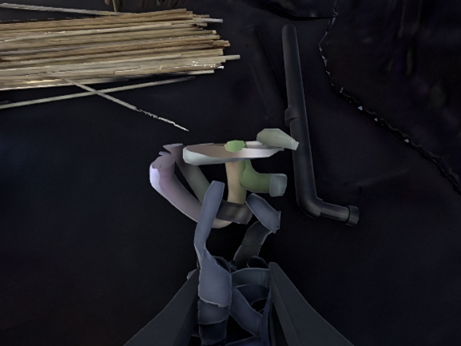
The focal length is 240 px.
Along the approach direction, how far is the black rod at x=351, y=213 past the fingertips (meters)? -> Around 0.039 m
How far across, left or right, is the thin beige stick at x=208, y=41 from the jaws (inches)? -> 1.0 in to the left
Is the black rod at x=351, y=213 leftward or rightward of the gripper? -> Right
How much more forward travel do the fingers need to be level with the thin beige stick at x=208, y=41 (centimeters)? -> Around 14.5 cm
